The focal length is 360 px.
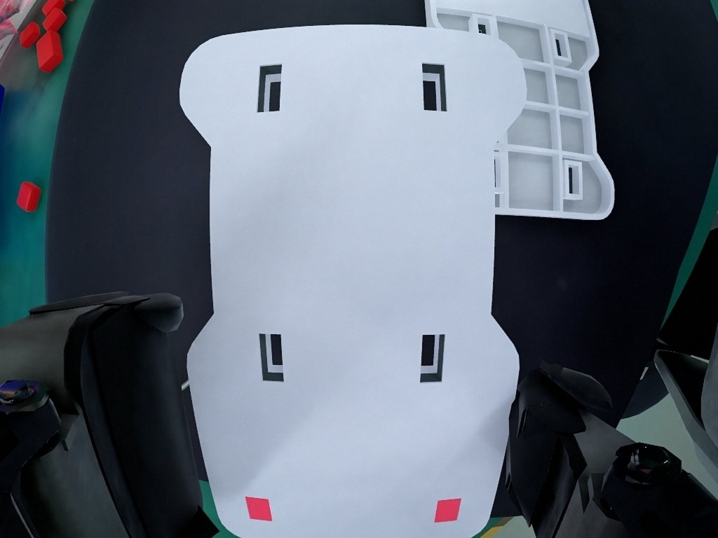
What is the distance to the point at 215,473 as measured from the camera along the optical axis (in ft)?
0.238

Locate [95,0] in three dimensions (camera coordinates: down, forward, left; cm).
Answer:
(-13.2, 10.7, 12.9)

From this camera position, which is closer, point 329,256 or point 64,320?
point 64,320

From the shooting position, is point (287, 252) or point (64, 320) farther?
point (287, 252)

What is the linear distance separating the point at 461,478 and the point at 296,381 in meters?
0.045

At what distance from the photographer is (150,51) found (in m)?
0.112

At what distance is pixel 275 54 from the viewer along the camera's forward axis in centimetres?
6.2

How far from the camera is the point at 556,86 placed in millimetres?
106

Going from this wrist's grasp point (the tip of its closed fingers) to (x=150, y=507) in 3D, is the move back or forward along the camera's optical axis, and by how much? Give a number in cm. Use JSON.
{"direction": "back", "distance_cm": 3.5}

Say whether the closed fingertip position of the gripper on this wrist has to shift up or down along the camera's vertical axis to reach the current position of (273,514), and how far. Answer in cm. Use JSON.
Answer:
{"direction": "down", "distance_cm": 2.9}

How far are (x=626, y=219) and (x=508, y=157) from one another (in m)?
0.062

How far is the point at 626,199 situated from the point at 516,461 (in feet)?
0.401

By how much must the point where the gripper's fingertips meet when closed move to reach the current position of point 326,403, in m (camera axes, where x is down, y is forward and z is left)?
(-0.005, -0.011, 0.005)

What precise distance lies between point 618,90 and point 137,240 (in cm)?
21.0

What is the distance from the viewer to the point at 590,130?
0.353 ft

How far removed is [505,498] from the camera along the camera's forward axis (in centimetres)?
13.7

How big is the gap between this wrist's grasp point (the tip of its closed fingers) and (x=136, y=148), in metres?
0.122

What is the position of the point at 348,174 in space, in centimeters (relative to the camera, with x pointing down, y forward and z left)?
(-1.7, 6.4, 0.2)

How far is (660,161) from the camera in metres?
0.117

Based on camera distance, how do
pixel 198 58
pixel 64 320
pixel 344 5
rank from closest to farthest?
pixel 64 320 < pixel 198 58 < pixel 344 5

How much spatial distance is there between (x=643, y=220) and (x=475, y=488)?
0.129 meters

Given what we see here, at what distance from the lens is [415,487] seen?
0.238ft

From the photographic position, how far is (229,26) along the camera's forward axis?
11.2 cm

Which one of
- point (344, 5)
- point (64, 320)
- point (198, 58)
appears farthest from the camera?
point (344, 5)

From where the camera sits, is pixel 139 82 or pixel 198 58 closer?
pixel 198 58

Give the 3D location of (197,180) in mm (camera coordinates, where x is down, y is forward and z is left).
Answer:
(-32, 119, 59)

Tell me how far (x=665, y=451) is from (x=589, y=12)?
6.26 inches
